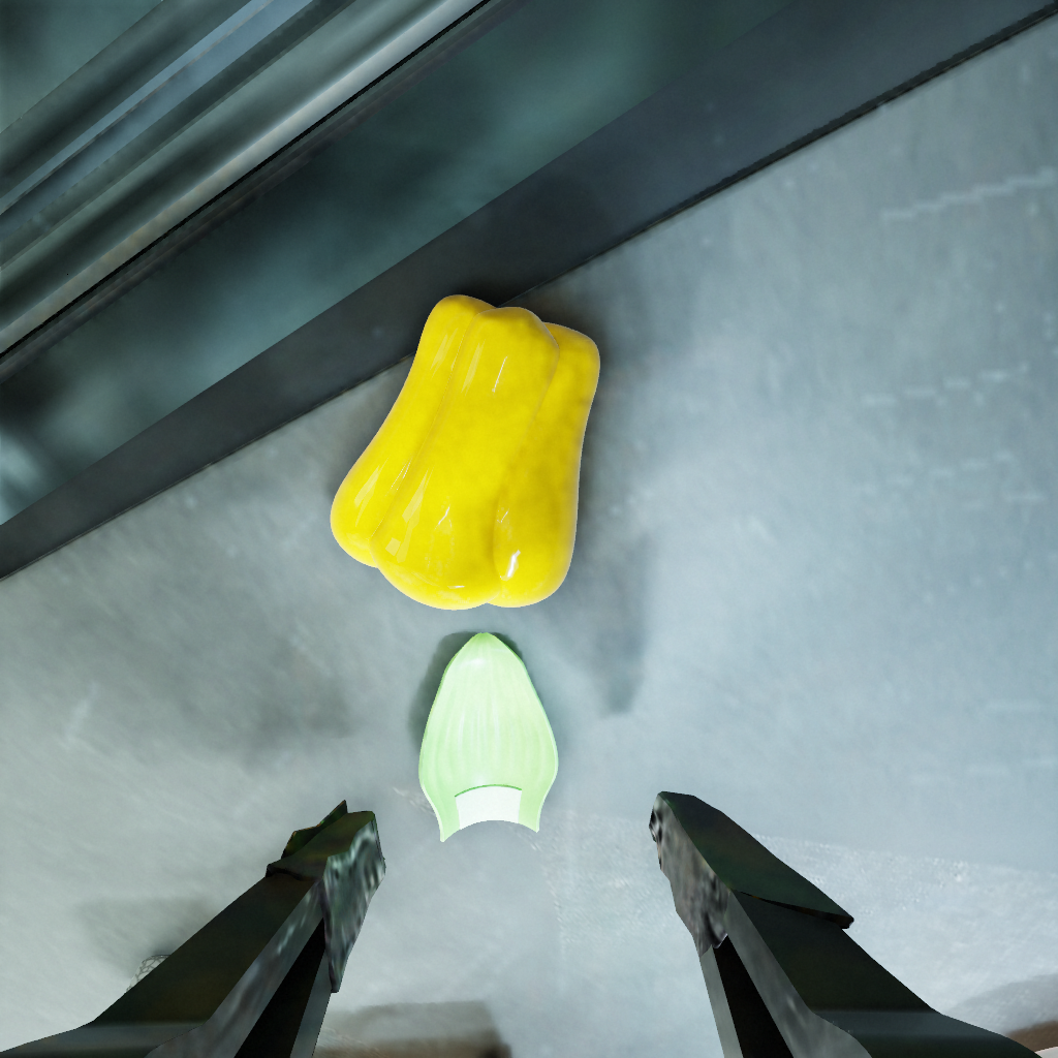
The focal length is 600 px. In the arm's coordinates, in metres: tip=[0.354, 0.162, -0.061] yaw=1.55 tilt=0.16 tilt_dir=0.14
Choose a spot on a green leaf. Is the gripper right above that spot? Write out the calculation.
Green leaf: at (478, 753)
Going straight down, the gripper lands at: (517, 760)
Error right in the image ≈ -0.010 m
Error up in the image ≈ 0.002 m
Image right, in the arm's axes = (cos(yaw), sin(yaw)) = (cos(1.55), sin(1.55)) = (0.021, 1.000)
Image up, in the arm's axes = (-sin(yaw), cos(yaw)) = (-1.000, 0.021)
Move = error right · image right + error up · image up = -0.010 · (0.021, 1.000) + 0.002 · (-1.000, 0.021) = (-0.002, -0.010) m
Target = tip + move = (0.354, 0.162) + (-0.002, -0.010) = (0.352, 0.152) m
Distance to move = √((-0.002)² + (-0.010)²) = 0.010 m
Lined up (within 0.02 m)? 0.010 < 0.02, so yes
